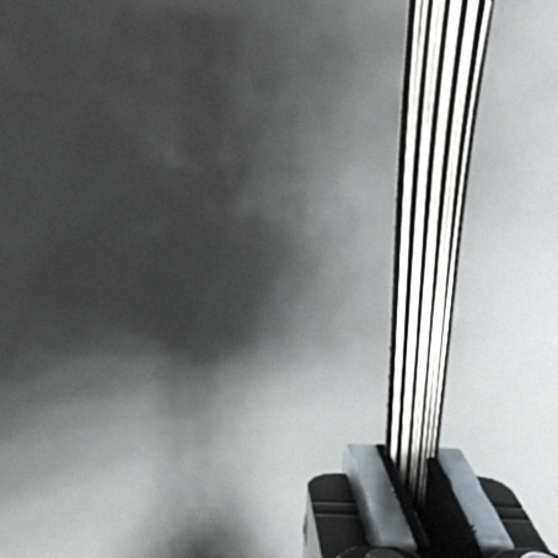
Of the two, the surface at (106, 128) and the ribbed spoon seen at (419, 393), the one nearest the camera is the ribbed spoon seen at (419, 393).
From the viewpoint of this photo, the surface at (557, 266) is 9.5 inches away.
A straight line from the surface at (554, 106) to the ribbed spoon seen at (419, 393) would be 4.1 inches long.
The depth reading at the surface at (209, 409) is 9.6 inches.
